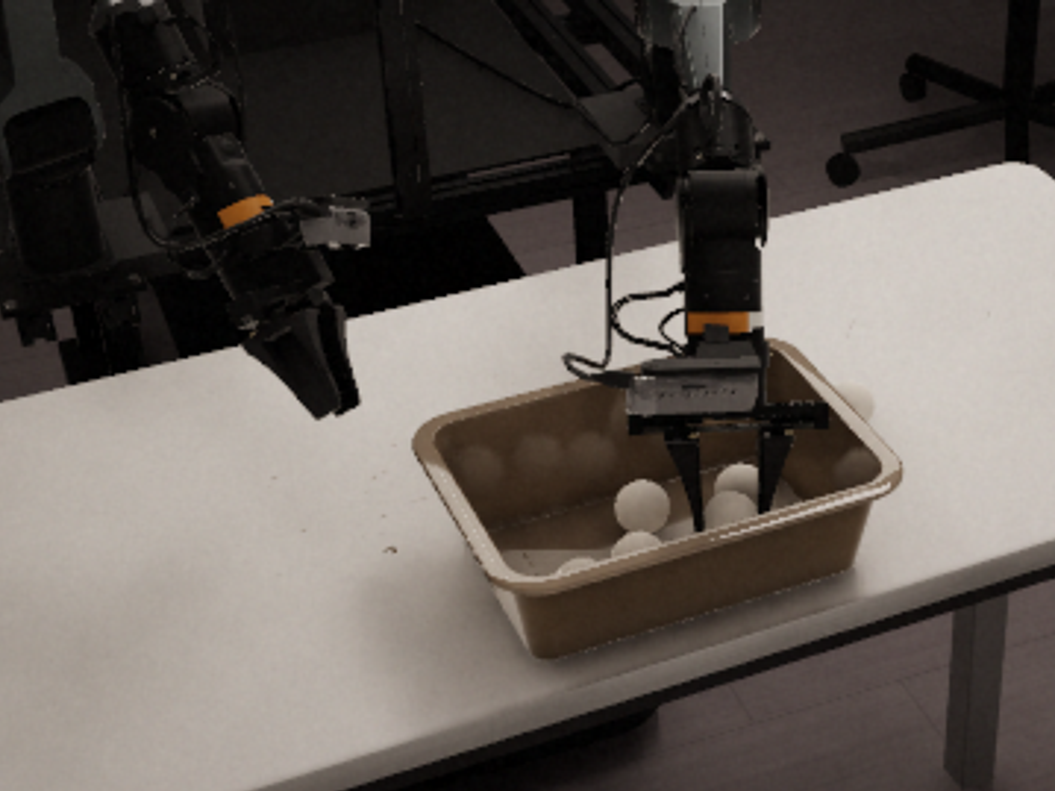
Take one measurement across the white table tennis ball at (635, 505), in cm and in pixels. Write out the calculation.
Real size ≈ 4.1 cm
Edges: (614, 505), (670, 505)
Size in the image = 670 - 614 = 56 px
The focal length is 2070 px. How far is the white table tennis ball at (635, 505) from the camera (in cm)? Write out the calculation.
Distance from the camera = focal length * real size / size in the image = 2070 * 4.1 / 56 = 151.6 cm
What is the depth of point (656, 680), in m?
1.44
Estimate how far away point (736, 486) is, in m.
1.54
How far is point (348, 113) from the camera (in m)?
2.14
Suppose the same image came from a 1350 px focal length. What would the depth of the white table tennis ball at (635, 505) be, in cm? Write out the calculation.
Distance from the camera = focal length * real size / size in the image = 1350 * 4.1 / 56 = 98.8 cm
